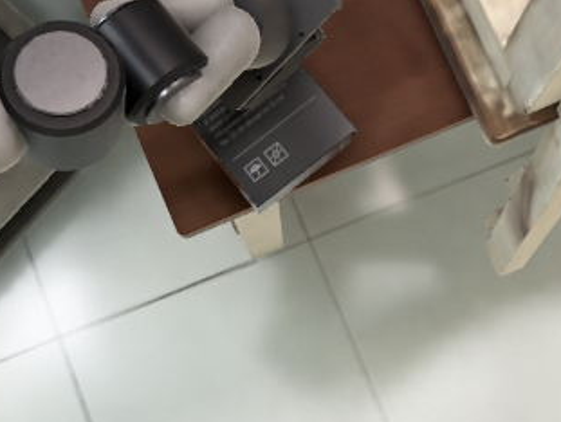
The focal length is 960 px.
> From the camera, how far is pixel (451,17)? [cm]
From the lens, pixel (451,17) is about 71.3 centimeters away.
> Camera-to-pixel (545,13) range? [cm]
From the lens, pixel (545,13) is about 53.5 centimeters away.
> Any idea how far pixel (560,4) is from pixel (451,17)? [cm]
Going straight from pixel (560,4) to pixel (451,17) covers 21.4 centimeters.
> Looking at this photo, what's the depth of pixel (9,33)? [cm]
From the lens, pixel (9,33) is about 132.9 centimeters away.
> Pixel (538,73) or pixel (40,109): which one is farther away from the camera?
Seen from the camera, of pixel (538,73) and pixel (40,109) the further one is pixel (538,73).
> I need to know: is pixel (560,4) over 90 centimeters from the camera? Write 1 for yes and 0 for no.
0
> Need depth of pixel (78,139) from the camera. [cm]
The camera is separated from pixel (78,139) by 47.1 centimeters.
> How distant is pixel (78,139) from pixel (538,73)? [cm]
distance from pixel (538,73) to pixel (78,139) is roughly 29.9 centimeters
